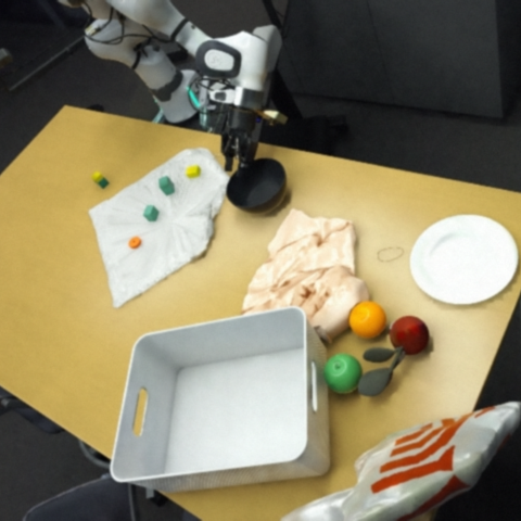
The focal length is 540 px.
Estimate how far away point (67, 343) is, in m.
1.400
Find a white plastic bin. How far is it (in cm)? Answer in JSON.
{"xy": [270, 405], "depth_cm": 113.3}
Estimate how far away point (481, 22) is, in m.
2.271
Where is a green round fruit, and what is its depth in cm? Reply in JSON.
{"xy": [344, 377], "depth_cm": 104.5}
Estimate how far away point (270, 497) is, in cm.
103.2
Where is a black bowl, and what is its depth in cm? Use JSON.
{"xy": [251, 197], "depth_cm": 149.1}
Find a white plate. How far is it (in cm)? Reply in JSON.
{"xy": [464, 254], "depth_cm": 119.6}
